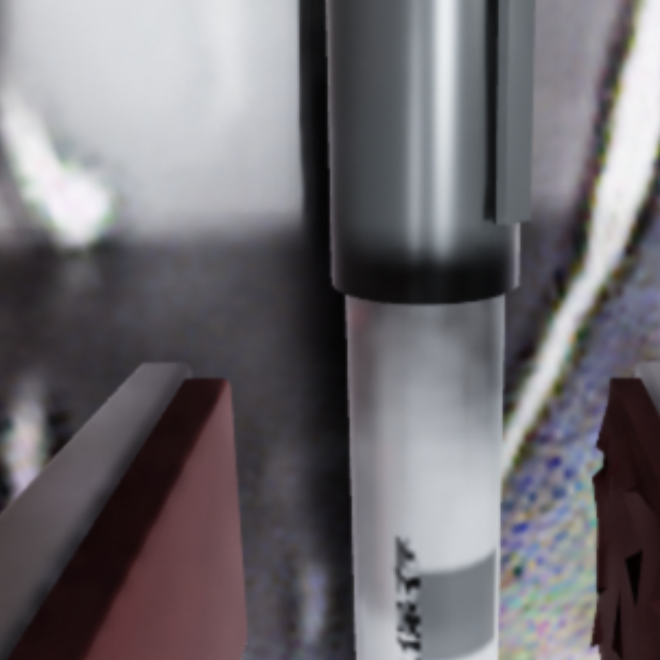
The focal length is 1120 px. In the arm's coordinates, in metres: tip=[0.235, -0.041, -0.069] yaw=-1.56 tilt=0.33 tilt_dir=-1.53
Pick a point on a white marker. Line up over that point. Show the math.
White marker: pixel (398, 470)
Spot straight below the gripper: (379, 466)
Error right in the picture ≈ 0.001 m
Error up in the picture ≈ 0.000 m
Picture right, in the arm's axes = (cos(yaw), sin(yaw)) = (cos(-1.56), sin(-1.56)) = (0.011, -1.000)
Picture up, in the arm's axes = (-sin(yaw), cos(yaw)) = (1.000, 0.011)
Move = error right × picture right + error up × picture up = 0.001 × (0.011, -1.000) + 0.000 × (1.000, 0.011) = (0.000, -0.001) m
Goal = tip + move = (0.235, -0.041) + (0.000, -0.001) = (0.235, -0.042) m
Length of the move = √(0.000² + (-0.001)²) = 0.001 m
Lined up before the move (within 0.02 m)? 0.001 < 0.02, so yes
